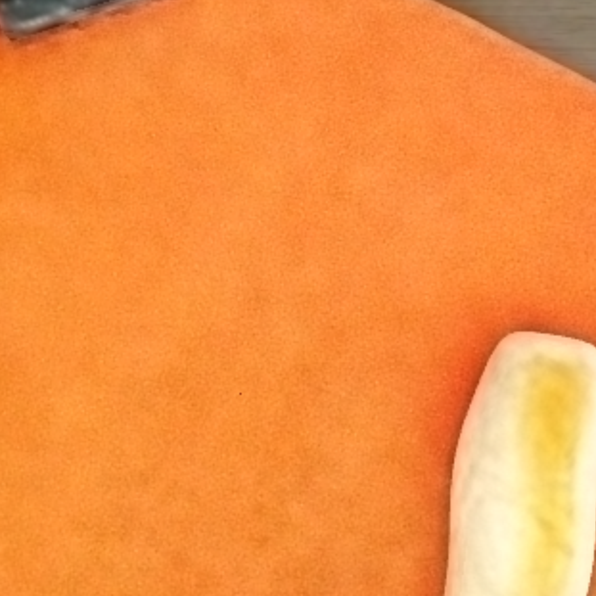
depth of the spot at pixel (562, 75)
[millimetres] about 164 mm
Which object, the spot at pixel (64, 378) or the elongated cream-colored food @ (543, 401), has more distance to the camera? the spot at pixel (64, 378)
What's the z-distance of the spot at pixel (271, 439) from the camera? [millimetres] about 178 mm
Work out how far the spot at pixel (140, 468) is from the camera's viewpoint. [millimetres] about 185 mm
